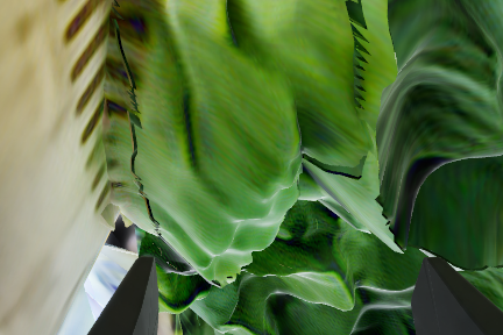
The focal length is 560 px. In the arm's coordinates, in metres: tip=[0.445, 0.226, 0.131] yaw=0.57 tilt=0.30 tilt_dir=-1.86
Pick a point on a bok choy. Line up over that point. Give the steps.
Bok choy: at (252, 43)
Where the gripper would land: (314, 118)
Error right in the image: about -0.018 m
Error up in the image: about 0.015 m
Image right, in the arm's axes = (cos(yaw), sin(yaw)) = (cos(0.57), sin(0.57)) = (0.842, 0.540)
Image up, in the arm's axes = (-sin(yaw), cos(yaw)) = (-0.540, 0.842)
Move = error right * image right + error up * image up = -0.018 * (0.842, 0.540) + 0.015 * (-0.540, 0.842) = (-0.023, 0.003) m
New position = tip + move = (0.445, 0.226) + (-0.023, 0.003) = (0.422, 0.229) m
Distance to move = sqrt((-0.023)^2 + 0.003^2) = 0.023 m
Lined up already (within 0.02 m)? 0.023 >= 0.02, so no
